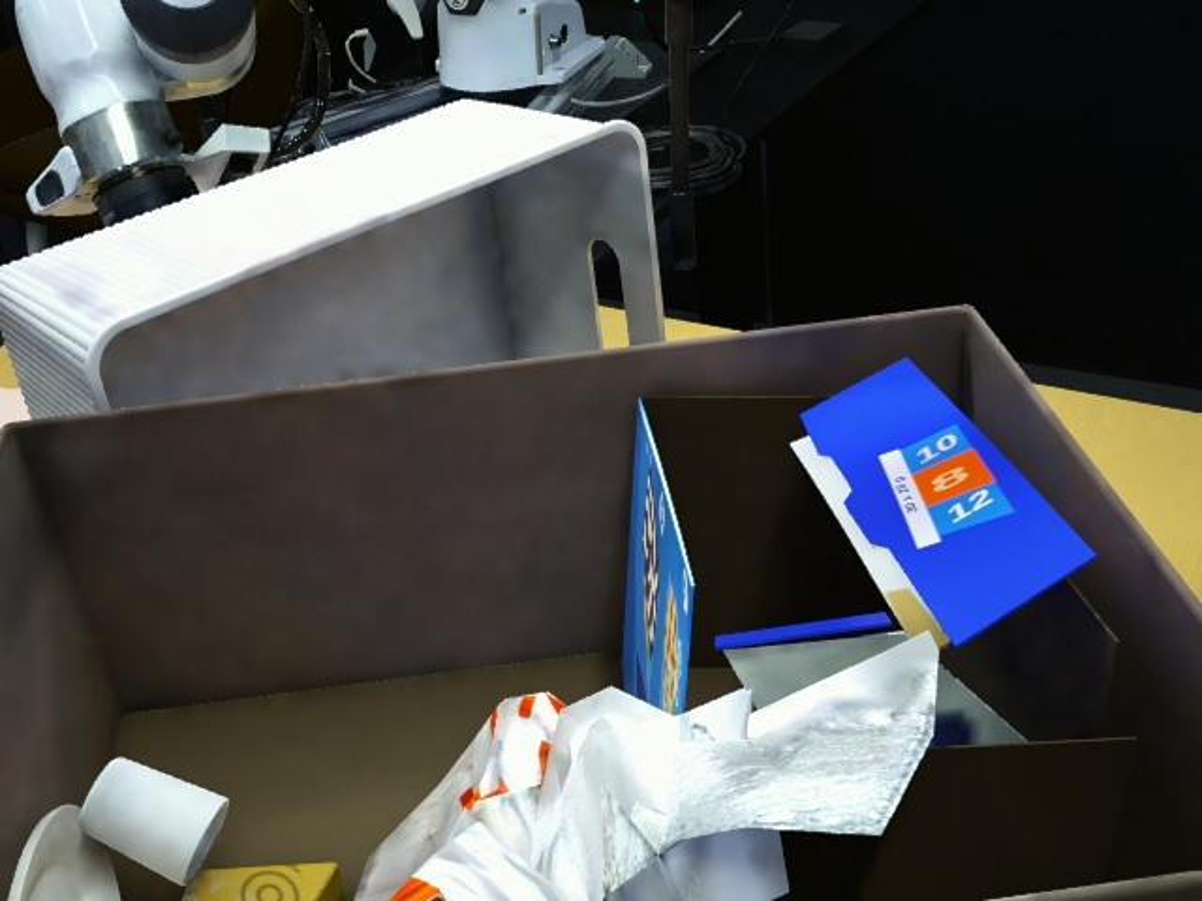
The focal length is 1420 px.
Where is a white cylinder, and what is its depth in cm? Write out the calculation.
Pixel: (145, 813)
Edge pixels: (41, 819), (193, 878)
Span in the image = sqrt((193 - 41)^2 + (878 - 819)^2) = 163 px
Physical span ≈ 7.0 cm
Depth = focal length * physical span / span in the image = 1420 * 7.0 / 163 = 61.0 cm
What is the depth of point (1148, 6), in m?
2.232
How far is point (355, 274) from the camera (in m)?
0.961
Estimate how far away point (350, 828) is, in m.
0.671
